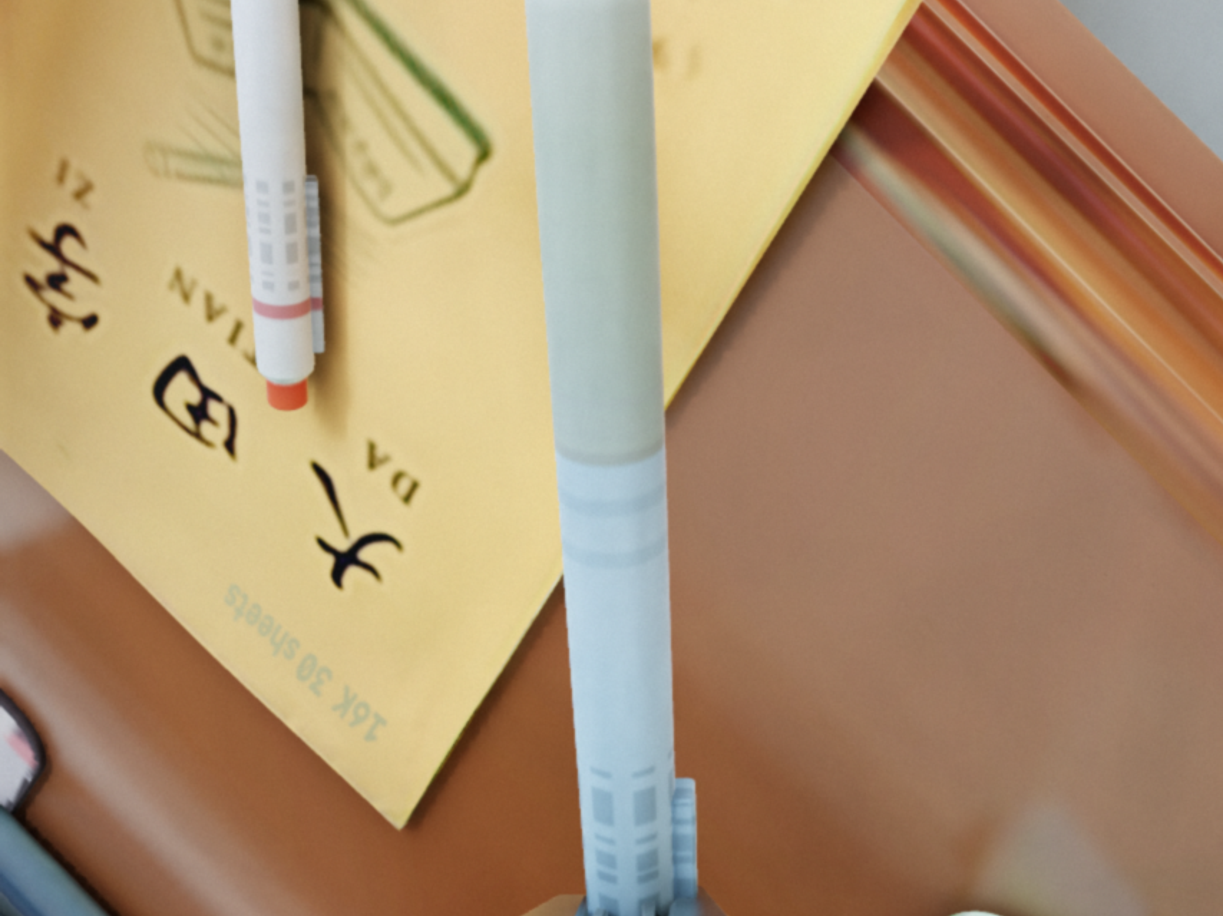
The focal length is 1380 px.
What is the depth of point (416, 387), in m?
0.271
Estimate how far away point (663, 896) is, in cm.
14.1
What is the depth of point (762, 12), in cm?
20.1
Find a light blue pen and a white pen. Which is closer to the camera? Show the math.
Light blue pen: pixel (597, 281), depth ≈ 10.7 cm
White pen: pixel (280, 162), depth ≈ 24.7 cm
Compare the depths: 10.7 < 24.7
Closer to the camera: light blue pen
